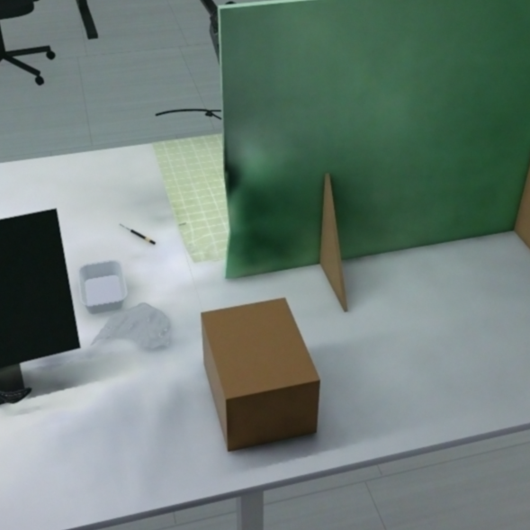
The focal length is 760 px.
camera-to-light gray wrapping distance (meters) ... 1.92
estimated width of the light gray food box at pixel <97, 286> (meters) ... 0.12
estimated 3D distance, the light gray food box at pixel <97, 286> to the screen board at pixel <446, 159> (meters) ... 0.99
